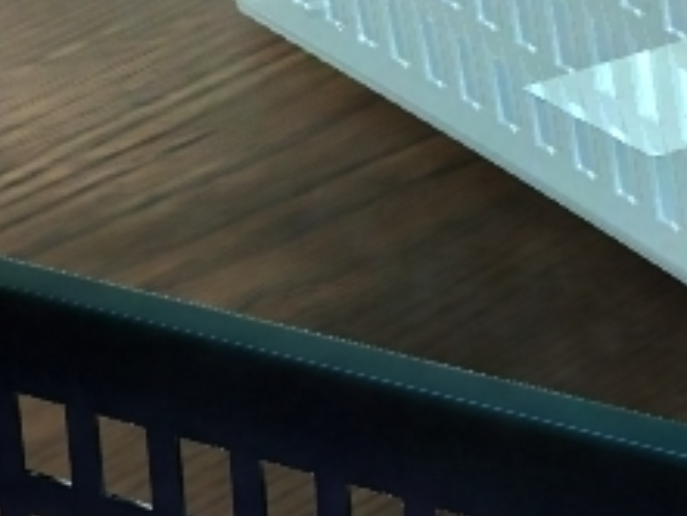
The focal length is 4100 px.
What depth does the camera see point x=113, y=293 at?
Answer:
17.6 inches
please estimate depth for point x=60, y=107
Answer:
29.6 inches
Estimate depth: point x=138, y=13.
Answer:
31.2 inches
